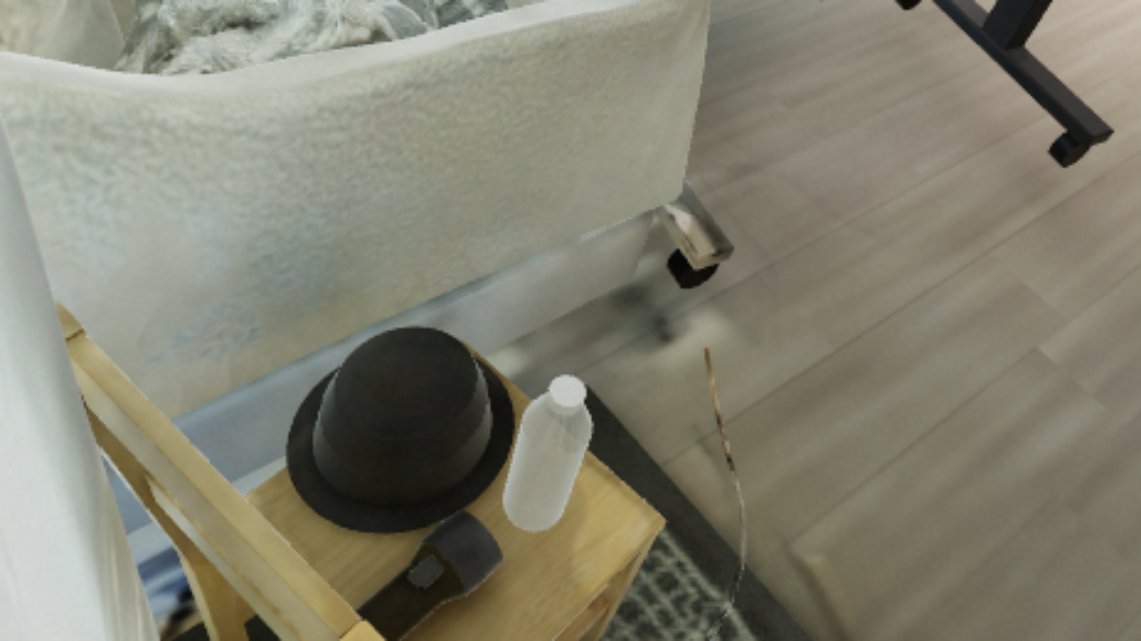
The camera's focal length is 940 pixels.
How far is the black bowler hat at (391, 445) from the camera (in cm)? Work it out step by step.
Actual size ≈ 20.0 cm
Edges: (320, 517), (478, 359)
Apparent size = √((478 - 320)² + (517 - 359)²) = 223 px
Distance = focal length × actual size / apparent size = 940 × 20.0 / 223 = 84.3 cm
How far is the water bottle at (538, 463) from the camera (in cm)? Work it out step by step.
Actual size ≈ 5.7 cm
Edges: (512, 456), (576, 473)
Apparent size = √((576 - 512)² + (473 - 456)²) = 66 px
Distance = focal length × actual size / apparent size = 940 × 5.7 / 66 = 81.2 cm
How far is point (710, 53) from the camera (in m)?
1.994
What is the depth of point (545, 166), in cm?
108.8
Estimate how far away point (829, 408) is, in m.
1.474
